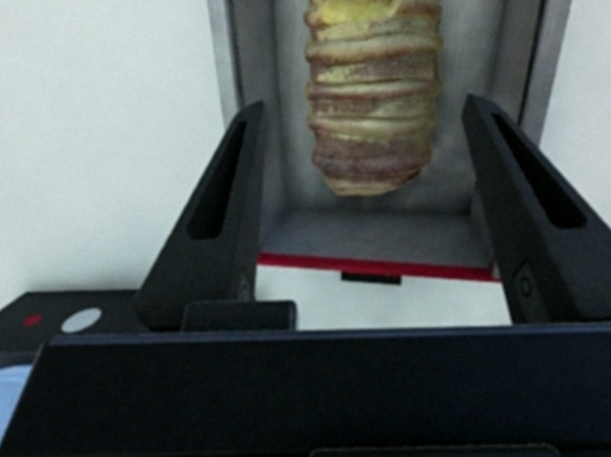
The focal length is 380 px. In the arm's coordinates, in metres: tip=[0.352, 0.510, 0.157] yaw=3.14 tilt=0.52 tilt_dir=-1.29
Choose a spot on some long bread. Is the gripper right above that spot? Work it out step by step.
Long bread: pixel (385, 127)
Where the gripper would land: (376, 86)
Gap right in the image ≈ 0.005 m
Gap up in the image ≈ -0.020 m
Image right, in the arm's axes = (cos(yaw), sin(yaw)) = (cos(3.14), sin(3.14)) = (-1.000, 0.002)
Image up, in the arm's axes = (-sin(yaw), cos(yaw)) = (-0.002, -1.000)
Move = gap right · image right + gap up · image up = 0.005 · (-1.000, 0.002) + (-0.020) · (-0.002, -1.000) = (-0.005, 0.020) m
Target = tip + move = (0.352, 0.510) + (-0.005, 0.020) = (0.347, 0.530) m
Length of the move = √((-0.005)² + 0.020²) = 0.021 m
Lined up (within 0.02 m)? 0.021 ≥ 0.02, so no
